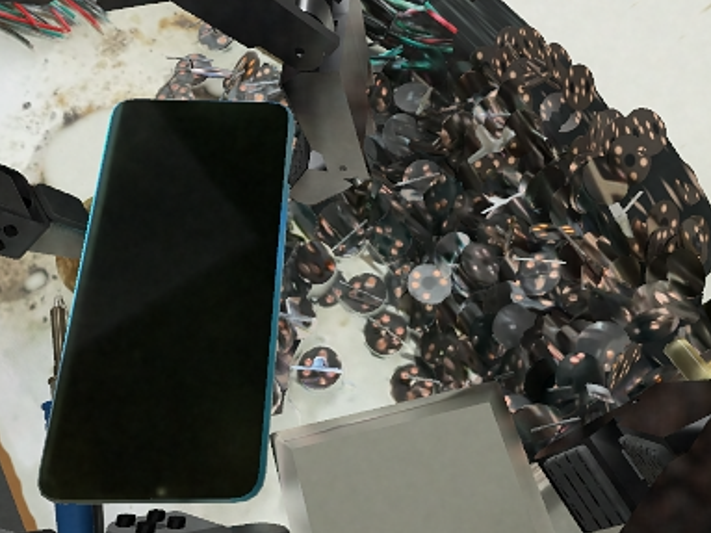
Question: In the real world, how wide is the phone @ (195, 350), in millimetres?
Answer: 76

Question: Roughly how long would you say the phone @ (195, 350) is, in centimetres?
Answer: 15.9

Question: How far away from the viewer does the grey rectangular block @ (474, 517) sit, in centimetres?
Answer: 14.0

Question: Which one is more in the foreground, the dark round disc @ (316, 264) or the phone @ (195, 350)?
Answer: phone

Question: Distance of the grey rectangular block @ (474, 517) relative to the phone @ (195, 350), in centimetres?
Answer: 11.8

